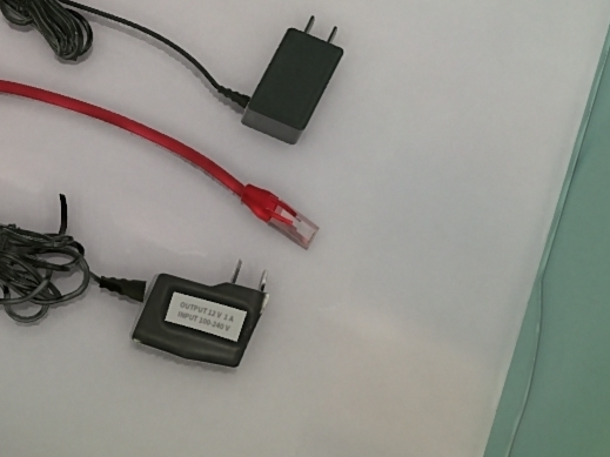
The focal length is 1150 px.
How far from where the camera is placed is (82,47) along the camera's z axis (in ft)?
1.83

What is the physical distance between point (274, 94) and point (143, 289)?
11.0 cm

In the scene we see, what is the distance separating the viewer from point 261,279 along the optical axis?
545 millimetres

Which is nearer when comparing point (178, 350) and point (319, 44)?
point (178, 350)

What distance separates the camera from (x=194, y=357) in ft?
1.70

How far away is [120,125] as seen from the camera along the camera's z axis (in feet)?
1.84

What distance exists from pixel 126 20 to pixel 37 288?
13.9cm

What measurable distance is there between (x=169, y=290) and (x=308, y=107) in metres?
0.11

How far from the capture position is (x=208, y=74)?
1.843 ft

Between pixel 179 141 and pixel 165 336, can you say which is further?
pixel 179 141

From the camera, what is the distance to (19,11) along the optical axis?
1.849ft

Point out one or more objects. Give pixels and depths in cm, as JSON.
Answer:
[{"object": "red network cable", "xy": [35, 95], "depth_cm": 55.8}, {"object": "small black power adapter", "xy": [296, 64], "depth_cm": 55.5}]

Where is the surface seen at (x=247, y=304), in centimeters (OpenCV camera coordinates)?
(-2.6, 3.4, 52.7)

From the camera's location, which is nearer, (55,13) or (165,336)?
(165,336)

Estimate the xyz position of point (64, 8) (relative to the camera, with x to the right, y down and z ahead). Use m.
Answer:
(-0.117, -0.107, 0.562)

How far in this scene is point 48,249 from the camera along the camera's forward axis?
531 mm

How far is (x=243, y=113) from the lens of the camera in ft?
1.84
